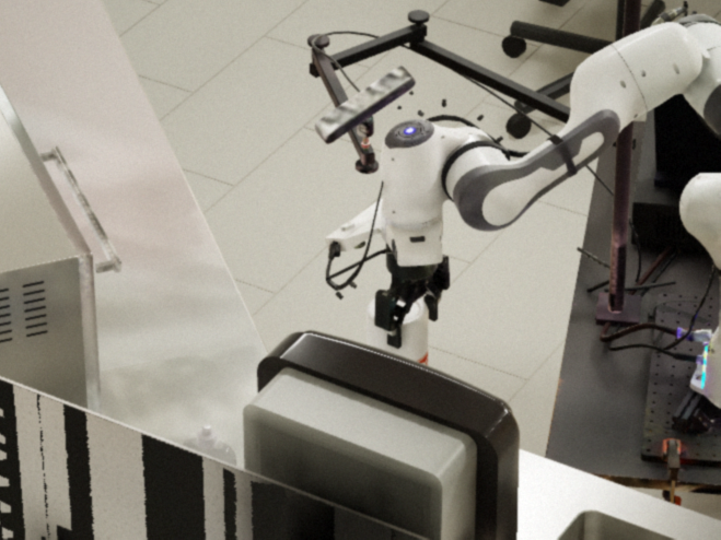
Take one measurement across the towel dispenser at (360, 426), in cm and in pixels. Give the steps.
Actual size ≈ 34.5 cm
Edge pixels: (257, 387), (518, 486)
Size in the image = √((518 - 257)² + (486 - 387)²) = 279 px
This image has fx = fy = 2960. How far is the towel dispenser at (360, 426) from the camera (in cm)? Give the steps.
Depth = focal length × actual size / size in the image = 2960 × 34.5 / 279 = 366.0 cm
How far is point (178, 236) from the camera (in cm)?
497.0
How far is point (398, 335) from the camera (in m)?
4.305
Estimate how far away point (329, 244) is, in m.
4.271
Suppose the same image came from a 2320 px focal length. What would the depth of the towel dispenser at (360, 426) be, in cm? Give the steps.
Depth = focal length × actual size / size in the image = 2320 × 34.5 / 279 = 286.9 cm
